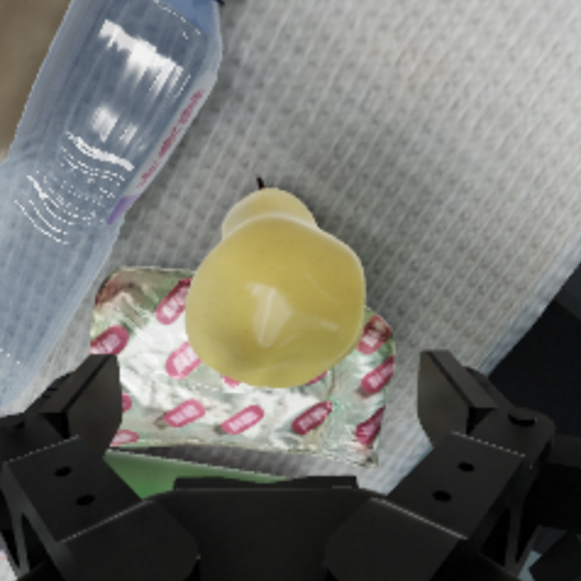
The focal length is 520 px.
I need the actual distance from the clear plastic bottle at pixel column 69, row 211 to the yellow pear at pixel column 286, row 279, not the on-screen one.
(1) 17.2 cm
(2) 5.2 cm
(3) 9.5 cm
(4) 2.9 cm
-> (3) 9.5 cm
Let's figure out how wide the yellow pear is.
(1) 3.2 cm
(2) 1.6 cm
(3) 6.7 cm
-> (3) 6.7 cm
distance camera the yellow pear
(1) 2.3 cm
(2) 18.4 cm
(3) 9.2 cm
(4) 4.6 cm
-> (2) 18.4 cm
